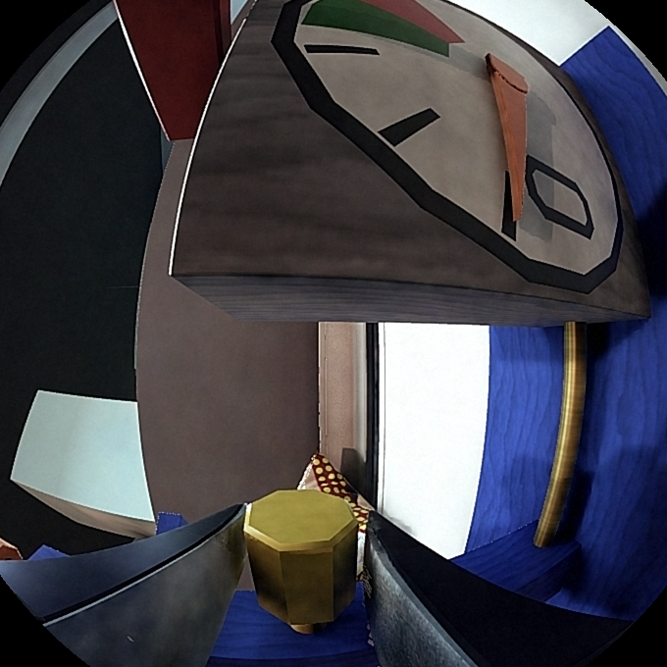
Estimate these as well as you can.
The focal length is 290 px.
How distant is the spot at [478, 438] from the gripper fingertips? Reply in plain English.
Distance from the claw tips to the spot at [478, 438] is estimated at 127 mm.
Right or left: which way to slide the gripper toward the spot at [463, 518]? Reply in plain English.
In this image, the spot at [463, 518] sits on the gripper's right.
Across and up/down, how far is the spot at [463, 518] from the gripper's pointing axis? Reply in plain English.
The alignment correction needed for the spot at [463, 518] in the gripper's own frame is 89 mm to the right and 65 mm down.
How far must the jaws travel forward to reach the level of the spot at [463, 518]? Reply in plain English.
In the gripper's forward direction, the gap from the tips to the spot at [463, 518] measures 94 mm.
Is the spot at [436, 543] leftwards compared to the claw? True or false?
False.
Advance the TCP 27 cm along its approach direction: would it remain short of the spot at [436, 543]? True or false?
False.
